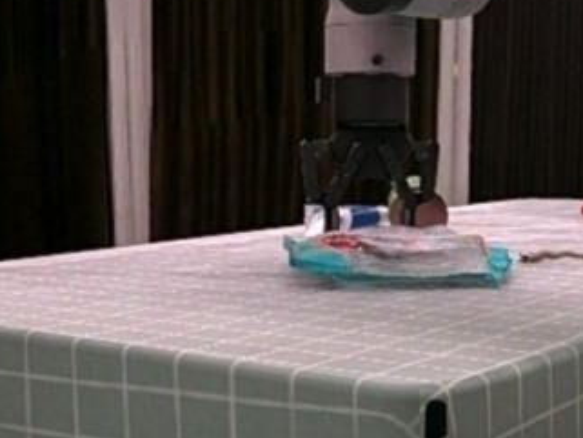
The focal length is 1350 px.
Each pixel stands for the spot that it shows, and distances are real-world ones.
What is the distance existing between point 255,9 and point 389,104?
3.351ft

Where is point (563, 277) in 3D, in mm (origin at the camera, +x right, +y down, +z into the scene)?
(257, 55, 1265)

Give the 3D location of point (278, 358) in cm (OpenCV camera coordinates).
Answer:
(-0.8, 9.0, 87.2)

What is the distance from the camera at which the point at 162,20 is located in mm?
2314

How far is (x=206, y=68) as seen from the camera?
90.90 inches

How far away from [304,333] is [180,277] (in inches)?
13.07

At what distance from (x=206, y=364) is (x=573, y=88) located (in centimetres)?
180.9

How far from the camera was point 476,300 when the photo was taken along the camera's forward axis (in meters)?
1.117

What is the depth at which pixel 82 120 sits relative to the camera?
176.1cm

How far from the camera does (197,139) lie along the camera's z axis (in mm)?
2326

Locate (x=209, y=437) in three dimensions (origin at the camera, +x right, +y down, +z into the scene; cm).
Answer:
(-5.2, 14.0, 87.8)

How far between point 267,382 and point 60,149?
0.971 m

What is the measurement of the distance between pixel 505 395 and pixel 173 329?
265 mm

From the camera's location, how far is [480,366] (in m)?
0.843

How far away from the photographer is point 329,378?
0.817m

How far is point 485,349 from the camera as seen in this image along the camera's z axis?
2.946 feet

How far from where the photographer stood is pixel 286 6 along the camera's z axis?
2269 mm
